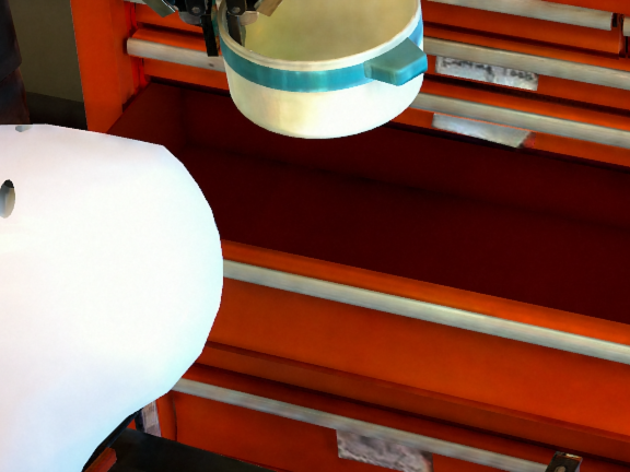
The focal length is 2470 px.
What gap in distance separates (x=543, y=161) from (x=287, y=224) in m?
0.185

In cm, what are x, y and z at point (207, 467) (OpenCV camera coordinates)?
(-6.2, 13.3, 142.0)

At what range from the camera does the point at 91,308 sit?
872 millimetres

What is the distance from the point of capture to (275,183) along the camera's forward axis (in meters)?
1.768

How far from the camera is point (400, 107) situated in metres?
1.486

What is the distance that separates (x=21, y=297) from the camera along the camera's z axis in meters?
0.869

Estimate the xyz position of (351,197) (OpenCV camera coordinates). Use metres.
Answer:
(0.026, -0.028, 1.748)

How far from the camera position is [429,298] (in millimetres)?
1518

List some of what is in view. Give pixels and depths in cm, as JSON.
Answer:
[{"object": "drawer", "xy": [446, 65], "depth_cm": 162.3}]

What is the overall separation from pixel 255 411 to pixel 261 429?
0.70 inches

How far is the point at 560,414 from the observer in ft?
5.058

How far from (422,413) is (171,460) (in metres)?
0.404

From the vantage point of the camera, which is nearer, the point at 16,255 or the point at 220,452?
the point at 16,255

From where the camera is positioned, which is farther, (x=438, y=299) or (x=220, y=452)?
(x=220, y=452)

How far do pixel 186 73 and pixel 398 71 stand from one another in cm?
31.6

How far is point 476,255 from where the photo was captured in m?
1.683

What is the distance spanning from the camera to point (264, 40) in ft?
5.090

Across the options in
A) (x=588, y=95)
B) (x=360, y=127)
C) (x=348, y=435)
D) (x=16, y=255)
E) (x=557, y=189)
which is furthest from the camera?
(x=348, y=435)
